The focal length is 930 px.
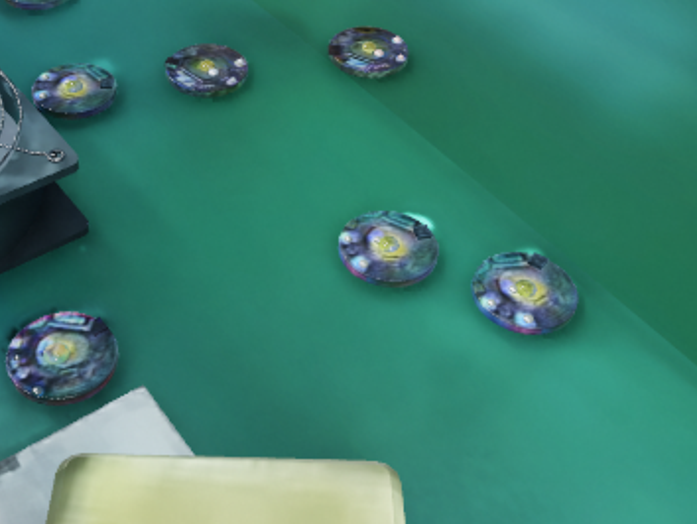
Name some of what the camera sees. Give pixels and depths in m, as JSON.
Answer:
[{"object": "round led board", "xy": [506, 276], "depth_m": 0.376}]

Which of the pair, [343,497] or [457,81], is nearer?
[343,497]

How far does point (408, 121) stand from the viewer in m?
0.448

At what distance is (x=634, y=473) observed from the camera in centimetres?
32.5

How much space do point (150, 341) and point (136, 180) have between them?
91 millimetres

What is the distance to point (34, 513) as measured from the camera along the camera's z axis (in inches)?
11.31

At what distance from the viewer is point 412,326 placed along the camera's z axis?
0.360 meters

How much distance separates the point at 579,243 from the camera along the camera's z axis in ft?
1.315

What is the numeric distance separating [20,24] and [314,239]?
215 millimetres

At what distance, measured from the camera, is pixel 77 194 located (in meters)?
0.393

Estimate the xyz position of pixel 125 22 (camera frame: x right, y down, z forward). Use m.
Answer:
(-0.118, -0.127, 0.486)

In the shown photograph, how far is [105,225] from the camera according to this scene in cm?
38.2

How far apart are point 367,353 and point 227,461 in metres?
0.202

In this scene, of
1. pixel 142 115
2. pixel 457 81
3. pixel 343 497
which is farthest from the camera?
pixel 457 81

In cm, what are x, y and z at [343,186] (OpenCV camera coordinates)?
(-0.3, -3.3, 41.2)

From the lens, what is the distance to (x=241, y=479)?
5.76 inches

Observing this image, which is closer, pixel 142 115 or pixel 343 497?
pixel 343 497

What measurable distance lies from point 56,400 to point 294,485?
19.3 cm
